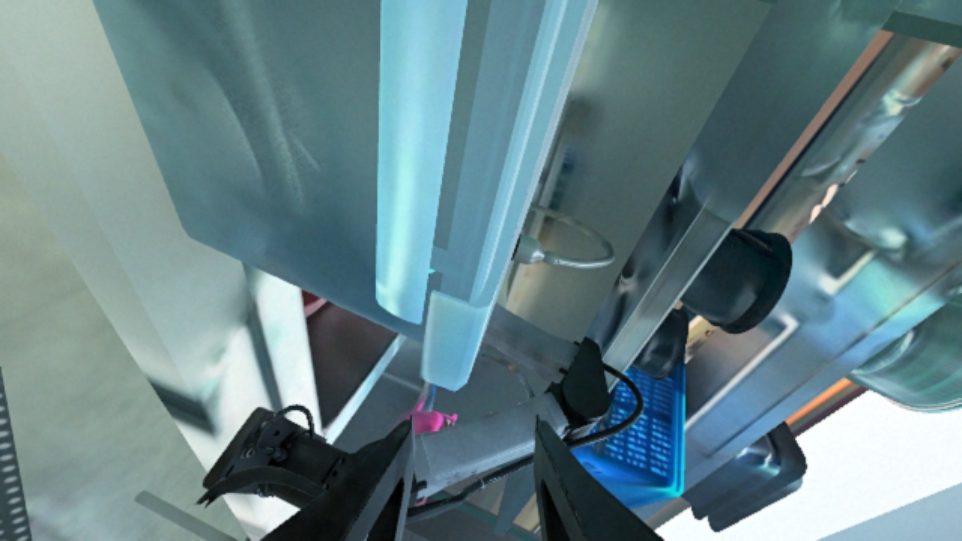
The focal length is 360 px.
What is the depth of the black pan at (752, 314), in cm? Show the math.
True size ≈ 17.0 cm
Edge pixels: (740, 333), (787, 239)
Size in pixels = √((787 − 740)² + (333 − 239)²) = 105 px
Depth = focal length × true size ÷ size in pixels = 360 × 17.0 ÷ 105 = 58.3 cm
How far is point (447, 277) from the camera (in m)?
0.150
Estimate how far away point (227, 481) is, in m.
0.287
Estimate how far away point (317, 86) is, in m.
0.121
